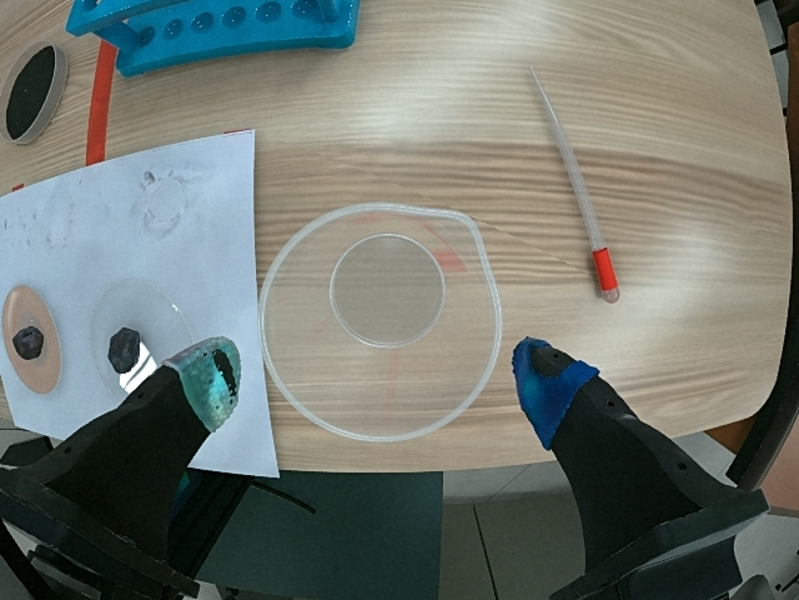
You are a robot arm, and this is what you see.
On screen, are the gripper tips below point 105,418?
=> No.
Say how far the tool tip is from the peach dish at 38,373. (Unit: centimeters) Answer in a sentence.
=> Distance from the claw tips to the peach dish at 38,373 is estimated at 31.0 centimeters.
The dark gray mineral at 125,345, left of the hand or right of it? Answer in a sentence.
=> Relative to the gripper, the dark gray mineral at 125,345 is on the left.
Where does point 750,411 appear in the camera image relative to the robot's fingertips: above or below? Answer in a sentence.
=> In the camera image, point 750,411 is below the robot's fingertips.
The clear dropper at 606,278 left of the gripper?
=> No
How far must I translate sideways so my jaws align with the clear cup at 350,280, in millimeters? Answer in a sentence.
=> The off-center distance of the clear cup at 350,280 from the gripper centerline is 18 millimeters to the left.
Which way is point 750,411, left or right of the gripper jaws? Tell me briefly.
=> Relative to the gripper, point 750,411 is on the right.
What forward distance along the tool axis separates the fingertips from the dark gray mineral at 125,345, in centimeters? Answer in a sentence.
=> Measured along the approach axis, the fingertips are short of the dark gray mineral at 125,345 by 4.4 centimeters.
